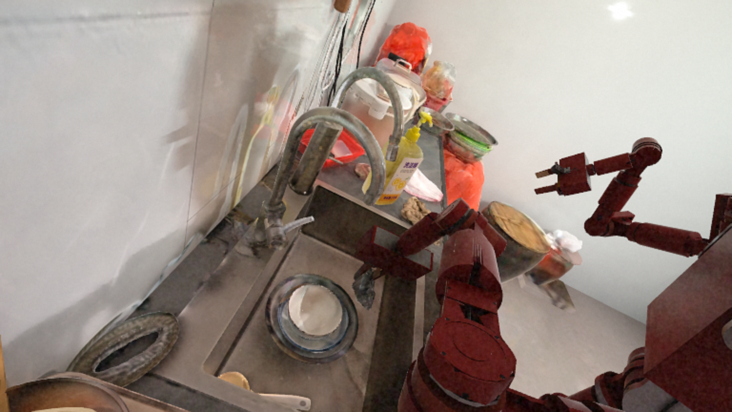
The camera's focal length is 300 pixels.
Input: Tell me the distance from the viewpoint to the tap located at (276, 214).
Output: 56.8 centimetres
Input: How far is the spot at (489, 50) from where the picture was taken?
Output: 182.3 centimetres
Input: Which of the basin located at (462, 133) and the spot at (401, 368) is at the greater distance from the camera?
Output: the basin located at (462, 133)
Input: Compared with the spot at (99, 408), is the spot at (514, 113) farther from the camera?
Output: yep
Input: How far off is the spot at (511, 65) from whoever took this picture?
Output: 184.6 centimetres
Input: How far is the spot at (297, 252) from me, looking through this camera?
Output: 88.9 centimetres
